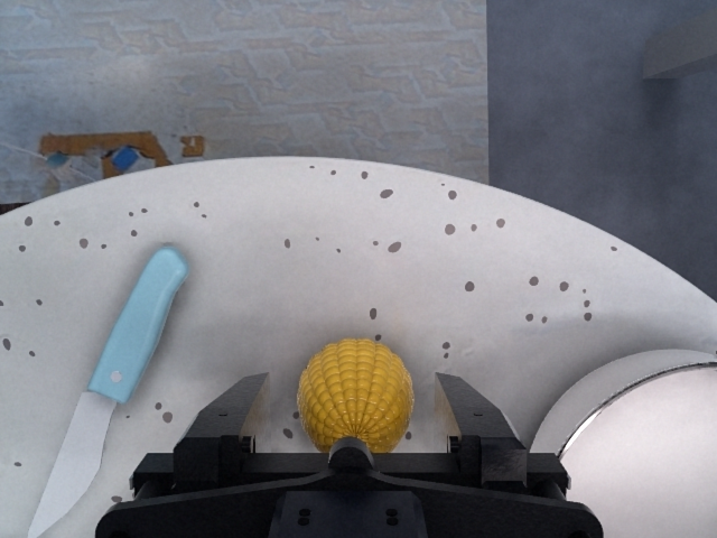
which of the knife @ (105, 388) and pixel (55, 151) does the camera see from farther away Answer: pixel (55, 151)
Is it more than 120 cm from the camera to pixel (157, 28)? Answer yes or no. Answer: no
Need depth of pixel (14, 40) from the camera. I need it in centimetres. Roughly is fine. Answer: 68 cm
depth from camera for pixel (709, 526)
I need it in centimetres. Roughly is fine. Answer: 21 cm
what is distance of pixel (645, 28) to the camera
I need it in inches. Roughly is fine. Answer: 27 in
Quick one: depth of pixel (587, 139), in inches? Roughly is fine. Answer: 28 in
